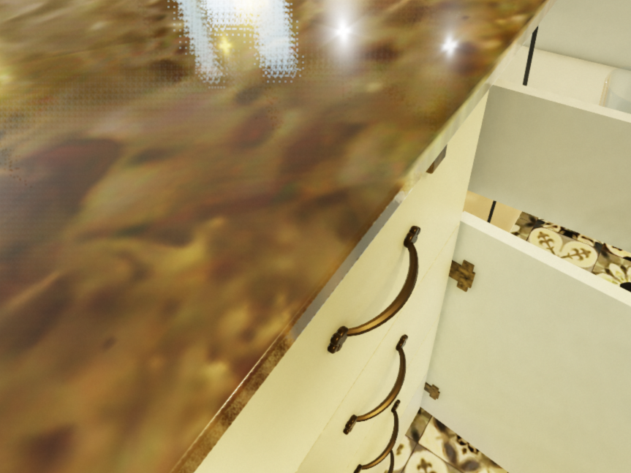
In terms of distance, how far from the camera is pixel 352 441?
22.00 inches

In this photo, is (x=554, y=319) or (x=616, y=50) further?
(x=616, y=50)

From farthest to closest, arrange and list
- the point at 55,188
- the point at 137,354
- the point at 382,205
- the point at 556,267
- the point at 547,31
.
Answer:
the point at 547,31
the point at 556,267
the point at 55,188
the point at 382,205
the point at 137,354

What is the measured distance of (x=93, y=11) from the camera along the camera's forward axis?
0.491 metres

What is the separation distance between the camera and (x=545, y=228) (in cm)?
147.4

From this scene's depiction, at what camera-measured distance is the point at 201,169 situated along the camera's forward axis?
0.318m

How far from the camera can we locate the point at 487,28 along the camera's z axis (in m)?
0.394

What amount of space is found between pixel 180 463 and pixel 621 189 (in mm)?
447

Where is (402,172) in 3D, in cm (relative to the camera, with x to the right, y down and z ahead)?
(5.6, -4.1, 29.7)

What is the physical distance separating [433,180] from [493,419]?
0.666 m

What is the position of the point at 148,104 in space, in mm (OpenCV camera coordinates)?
(-135, -107, 373)

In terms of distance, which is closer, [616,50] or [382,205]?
[382,205]

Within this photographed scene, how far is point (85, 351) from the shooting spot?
0.240 metres

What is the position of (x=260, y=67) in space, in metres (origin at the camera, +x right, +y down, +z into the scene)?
(-0.046, -0.143, 0.390)

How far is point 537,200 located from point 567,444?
1.539ft

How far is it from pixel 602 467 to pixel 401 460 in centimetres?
48.9

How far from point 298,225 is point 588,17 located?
616 mm

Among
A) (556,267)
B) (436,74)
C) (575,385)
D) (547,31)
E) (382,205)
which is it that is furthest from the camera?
(547,31)

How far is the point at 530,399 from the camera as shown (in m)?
0.727

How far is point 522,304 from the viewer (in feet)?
1.923

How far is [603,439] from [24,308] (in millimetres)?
745

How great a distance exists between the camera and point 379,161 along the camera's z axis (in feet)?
1.002

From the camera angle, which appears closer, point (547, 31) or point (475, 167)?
point (475, 167)
